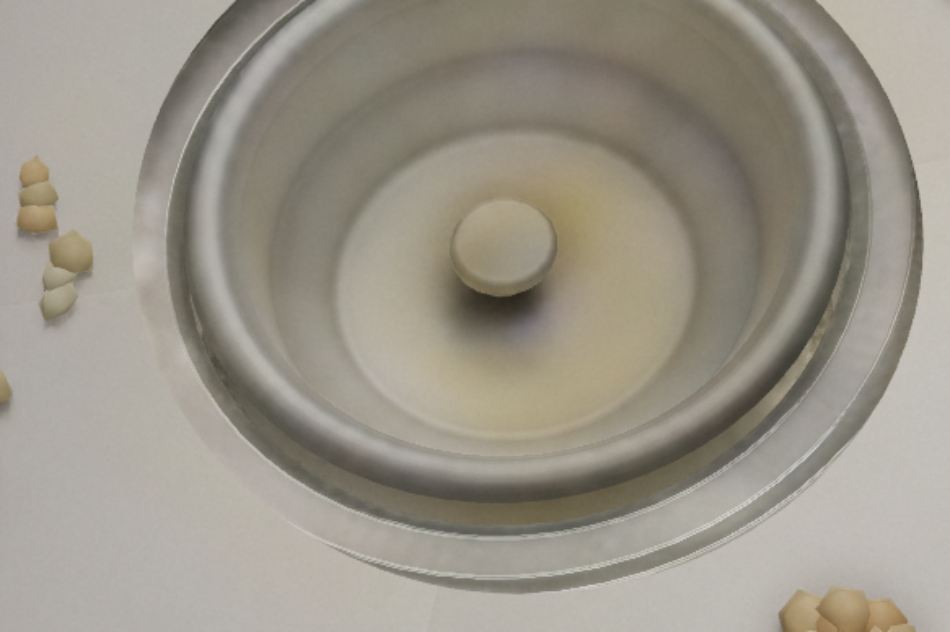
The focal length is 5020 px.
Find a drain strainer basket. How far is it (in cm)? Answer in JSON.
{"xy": [639, 196], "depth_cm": 61.5}
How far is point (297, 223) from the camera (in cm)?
60.6
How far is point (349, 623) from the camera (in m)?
0.561
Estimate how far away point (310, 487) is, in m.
0.574
